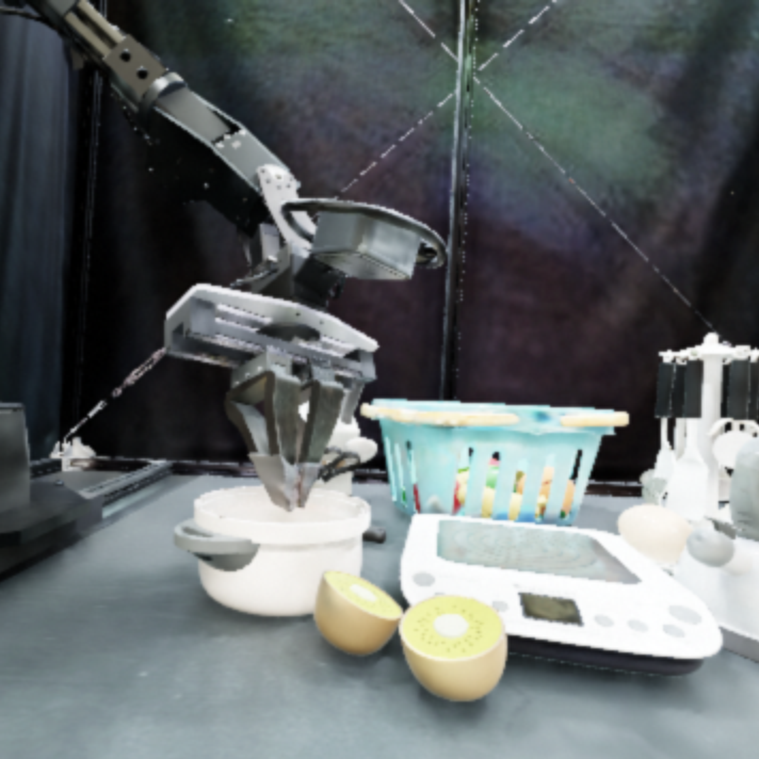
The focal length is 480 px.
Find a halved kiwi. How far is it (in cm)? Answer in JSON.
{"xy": [342, 606], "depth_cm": 22.9}
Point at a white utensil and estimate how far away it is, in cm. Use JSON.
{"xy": [725, 457], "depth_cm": 46.6}
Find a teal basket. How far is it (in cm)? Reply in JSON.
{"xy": [433, 442], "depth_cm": 47.5}
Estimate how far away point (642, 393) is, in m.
0.76
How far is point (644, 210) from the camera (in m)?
0.75
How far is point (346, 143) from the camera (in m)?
0.77
